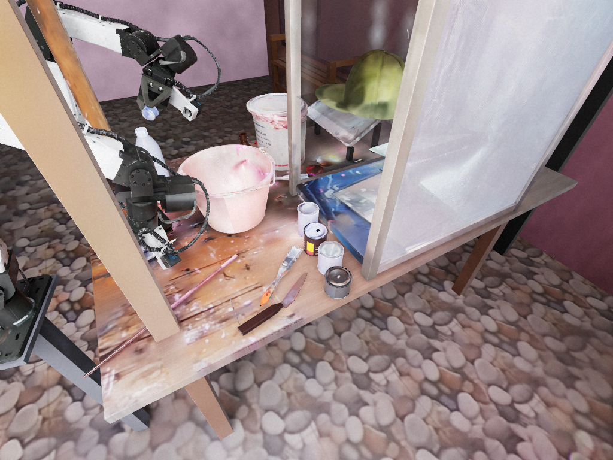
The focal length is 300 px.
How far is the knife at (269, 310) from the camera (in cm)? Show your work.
Physical size ≈ 17.4 cm
Edge pixels: (241, 334), (303, 283)
Apparent size = √((303 − 241)² + (334 − 283)²) = 80 px
Distance = focal length × physical size ÷ apparent size = 300 × 17.4 ÷ 80 = 65.2 cm
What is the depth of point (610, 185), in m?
1.403
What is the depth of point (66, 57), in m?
0.703
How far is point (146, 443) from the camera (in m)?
1.066
